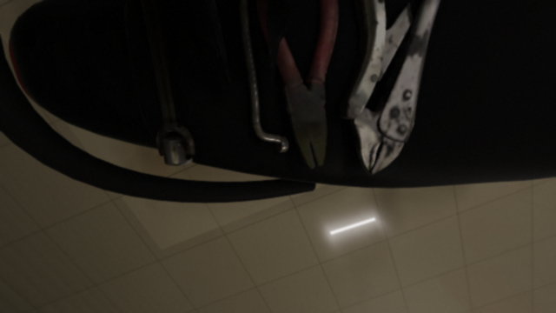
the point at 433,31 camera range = 17 centimeters
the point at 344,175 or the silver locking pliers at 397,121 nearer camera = the silver locking pliers at 397,121
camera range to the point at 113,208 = 110 centimeters
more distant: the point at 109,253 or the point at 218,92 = the point at 109,253
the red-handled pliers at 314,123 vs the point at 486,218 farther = the point at 486,218
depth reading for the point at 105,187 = 16 centimeters
